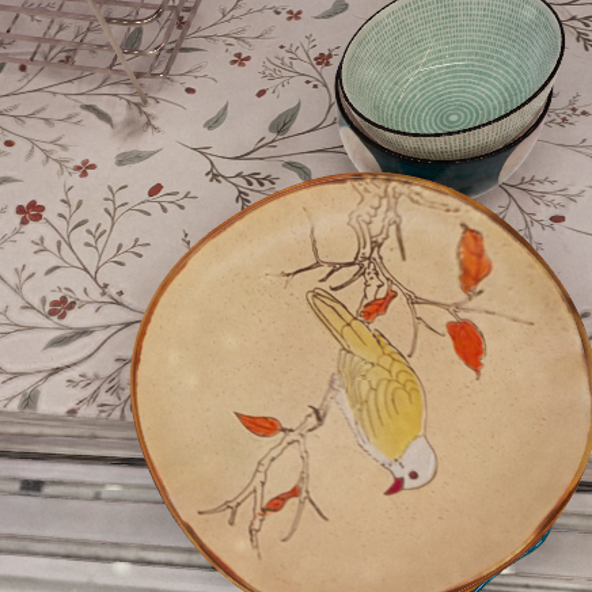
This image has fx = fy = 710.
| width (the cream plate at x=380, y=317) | 0.196 m. |
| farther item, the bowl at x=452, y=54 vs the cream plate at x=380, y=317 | The bowl. |
